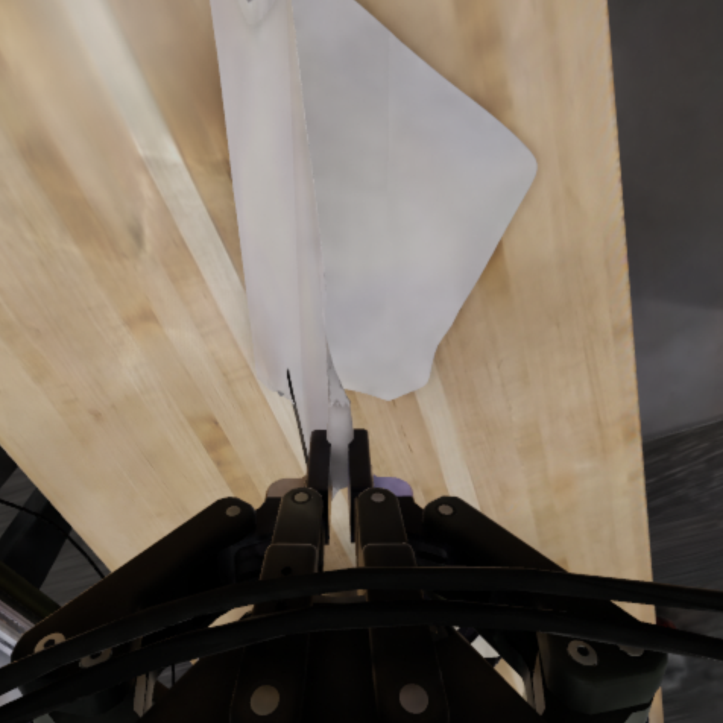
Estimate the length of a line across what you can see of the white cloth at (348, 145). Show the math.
True size ≈ 19.5 cm
Endpoints: (230, 161), (503, 125)
Size in the image = √((503 − 230)² + (161 − 125)²) = 275 px
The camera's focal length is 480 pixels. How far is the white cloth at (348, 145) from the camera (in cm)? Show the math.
Depth = focal length × true size / size in the image = 480 × 19.5 / 275 = 34.0 cm
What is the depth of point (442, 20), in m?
0.317
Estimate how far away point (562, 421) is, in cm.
47.3
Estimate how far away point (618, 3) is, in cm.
116.7
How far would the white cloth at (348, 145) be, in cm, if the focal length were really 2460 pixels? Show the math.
Depth = focal length × true size / size in the image = 2460 × 19.5 / 275 = 174.4 cm
